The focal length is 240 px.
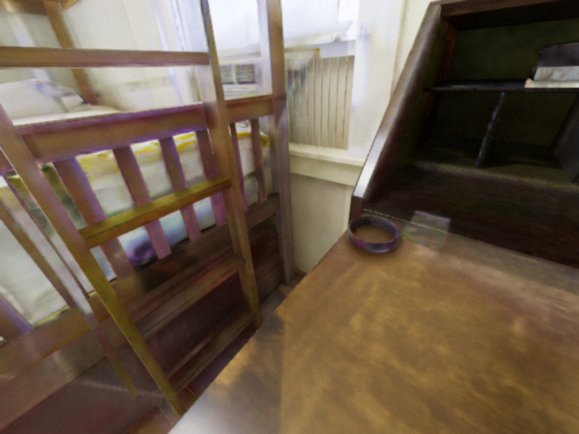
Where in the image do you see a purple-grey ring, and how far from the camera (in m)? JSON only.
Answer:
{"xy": [362, 244], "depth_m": 0.263}

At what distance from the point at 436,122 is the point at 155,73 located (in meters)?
1.466

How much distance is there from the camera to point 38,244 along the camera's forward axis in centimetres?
39.0

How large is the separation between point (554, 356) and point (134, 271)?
0.746 meters

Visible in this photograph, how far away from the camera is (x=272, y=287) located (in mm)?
1239

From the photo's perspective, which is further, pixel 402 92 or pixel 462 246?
pixel 402 92

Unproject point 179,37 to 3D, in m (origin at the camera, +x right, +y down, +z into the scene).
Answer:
(-0.512, -0.837, 1.113)

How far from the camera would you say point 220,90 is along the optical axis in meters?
0.570

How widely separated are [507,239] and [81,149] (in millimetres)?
701

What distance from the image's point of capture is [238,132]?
31.75 inches

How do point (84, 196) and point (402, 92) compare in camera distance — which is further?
point (84, 196)

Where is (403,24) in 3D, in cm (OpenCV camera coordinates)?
(30.0, -50.4, 62.7)

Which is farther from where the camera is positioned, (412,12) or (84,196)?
(412,12)

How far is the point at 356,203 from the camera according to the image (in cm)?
34.0

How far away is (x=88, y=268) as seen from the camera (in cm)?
46.2

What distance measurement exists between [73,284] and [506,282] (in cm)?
64.4

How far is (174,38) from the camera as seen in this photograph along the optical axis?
3.731 feet

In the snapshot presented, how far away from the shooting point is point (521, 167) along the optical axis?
432 mm
